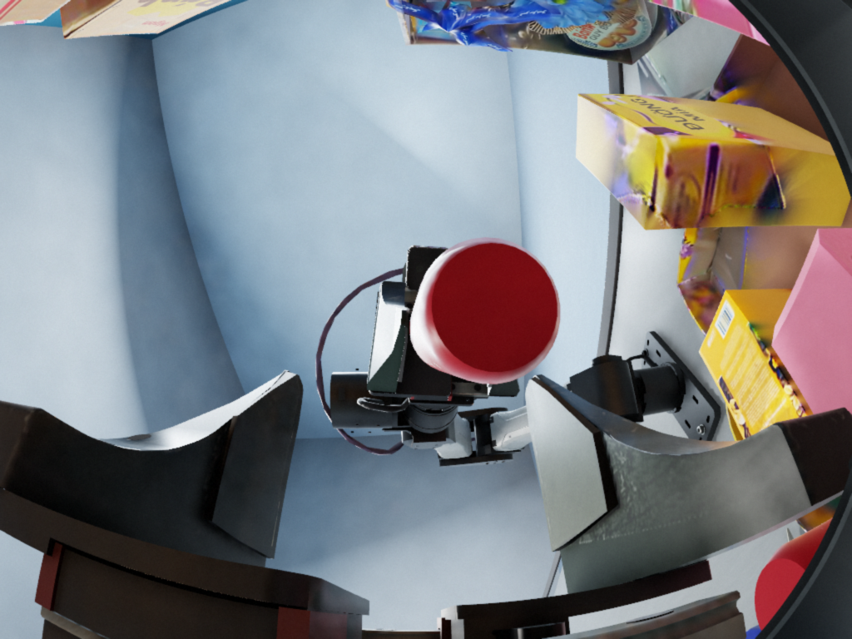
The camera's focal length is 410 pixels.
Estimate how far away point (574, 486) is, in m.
0.10
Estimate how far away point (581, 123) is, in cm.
23.2
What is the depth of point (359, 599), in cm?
5.1
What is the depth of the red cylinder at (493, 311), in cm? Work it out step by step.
True size ≈ 5.5 cm
Opposite edges: (419, 287), (557, 333)
Apparent size = √((557 − 419)² + (333 − 287)²) = 145 px
Distance from the camera = focal length × true size ÷ apparent size = 410 × 5.5 ÷ 145 = 15.6 cm
